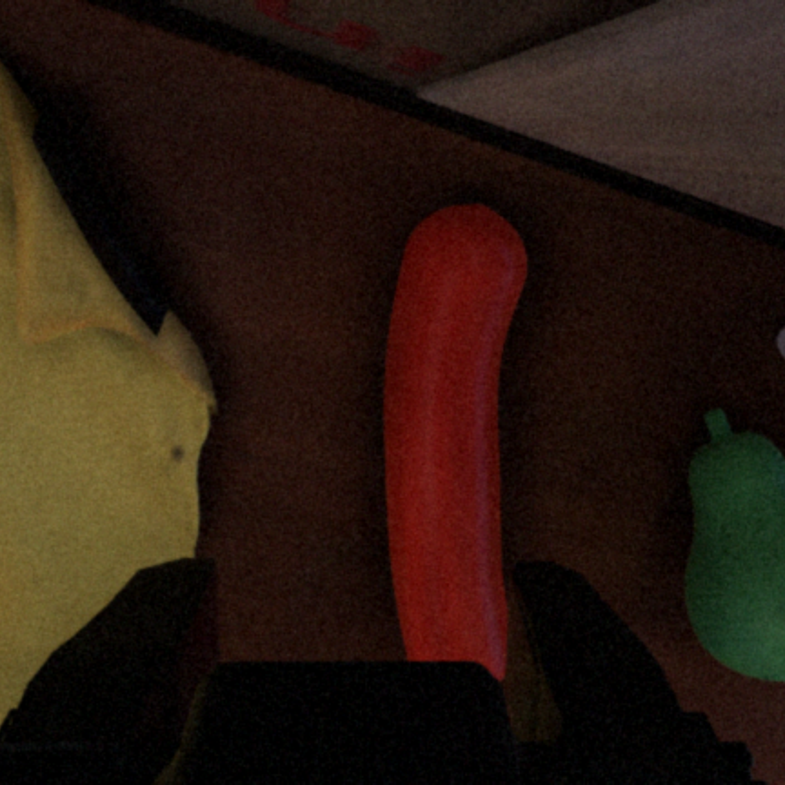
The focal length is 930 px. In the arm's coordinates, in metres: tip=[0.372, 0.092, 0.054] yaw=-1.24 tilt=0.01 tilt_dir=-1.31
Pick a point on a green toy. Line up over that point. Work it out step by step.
Green toy: pixel (784, 586)
Spot straight below the gripper: (365, 454)
Offset right in the picture: about 0.084 m
Offset up in the picture: about -0.013 m
Picture right, in the arm's axes = (cos(yaw), sin(yaw)) = (cos(-1.24), sin(-1.24)) = (0.325, -0.946)
Picture up, in the arm's axes = (-sin(yaw), cos(yaw)) = (0.946, 0.325)
Move = offset right * picture right + offset up * picture up = 0.084 * (0.325, -0.946) + (-0.013) * (0.946, 0.325) = (0.015, -0.084) m
New position = tip + move = (0.372, 0.092) + (0.015, -0.084) = (0.387, 0.008) m
Length of the move = sqrt(0.015^2 + (-0.084)^2) = 0.085 m
Lined up before moving (within 0.02 m)? 0.085 >= 0.02, so no
